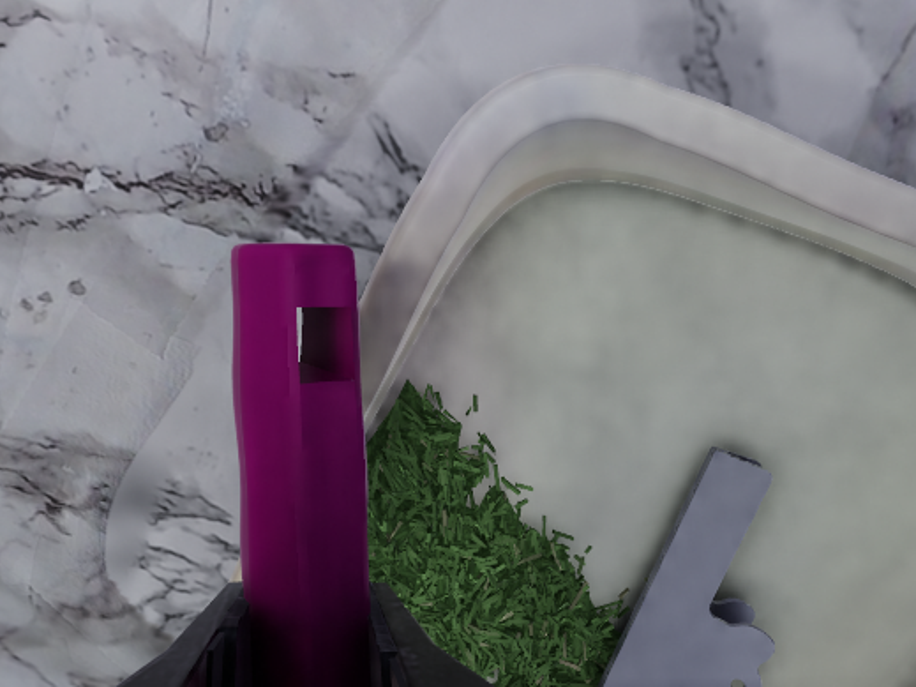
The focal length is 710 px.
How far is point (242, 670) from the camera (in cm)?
11.2
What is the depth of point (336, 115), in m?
0.227
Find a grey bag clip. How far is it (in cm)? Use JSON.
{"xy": [676, 656], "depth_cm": 25.5}
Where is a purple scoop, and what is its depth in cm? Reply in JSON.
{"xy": [304, 504], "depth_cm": 11.1}
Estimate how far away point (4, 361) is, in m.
0.253
